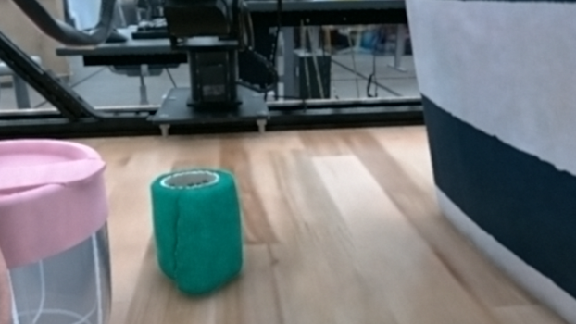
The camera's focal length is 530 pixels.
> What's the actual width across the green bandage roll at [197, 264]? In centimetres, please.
Around 4.8 centimetres, I'd say.
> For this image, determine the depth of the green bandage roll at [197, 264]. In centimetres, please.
Approximately 27.6 centimetres.
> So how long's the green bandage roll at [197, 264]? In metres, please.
It measures roughly 0.070 metres.
